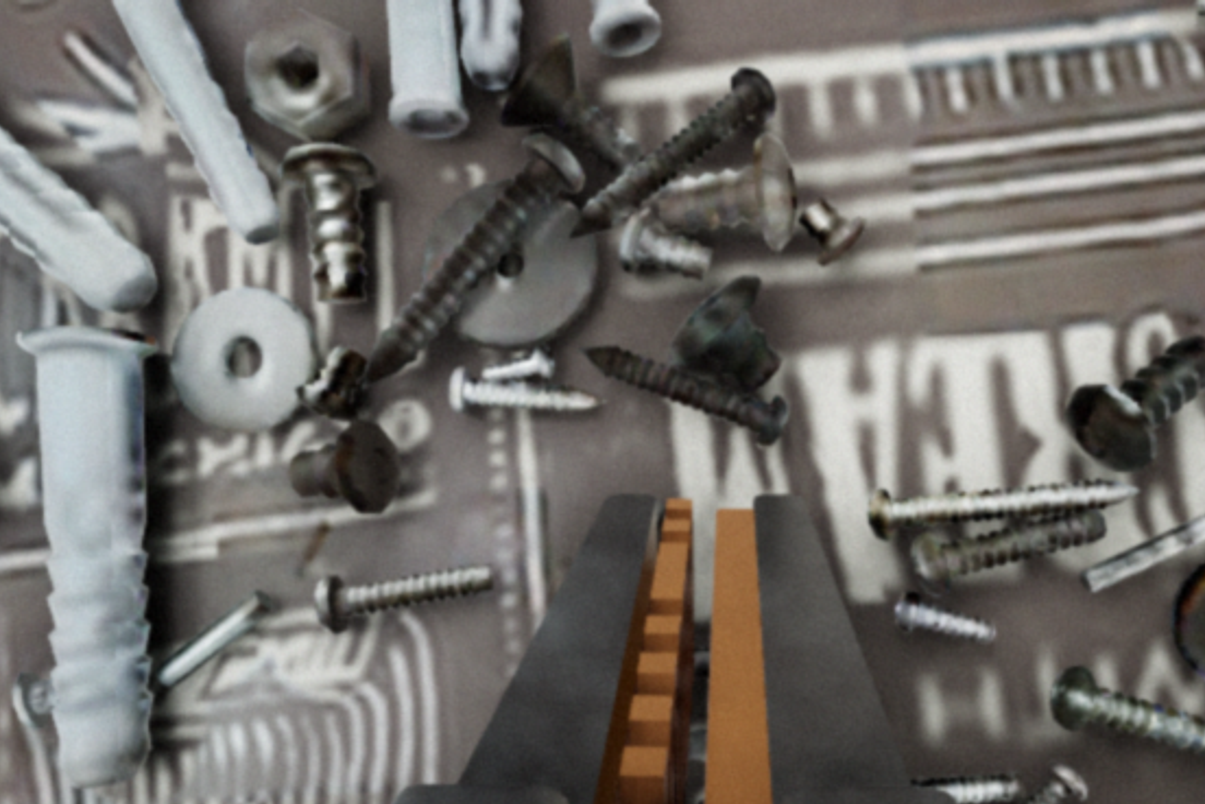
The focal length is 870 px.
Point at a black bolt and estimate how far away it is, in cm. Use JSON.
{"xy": [1129, 446], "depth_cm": 7.4}
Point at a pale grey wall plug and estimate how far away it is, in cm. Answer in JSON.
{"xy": [112, 597], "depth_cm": 7.5}
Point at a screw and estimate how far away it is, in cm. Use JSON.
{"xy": [1066, 501], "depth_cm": 7.8}
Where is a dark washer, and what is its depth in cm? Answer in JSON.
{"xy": [1203, 658], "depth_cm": 7.8}
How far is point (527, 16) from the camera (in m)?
0.09
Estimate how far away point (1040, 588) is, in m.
0.08
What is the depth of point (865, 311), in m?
0.08
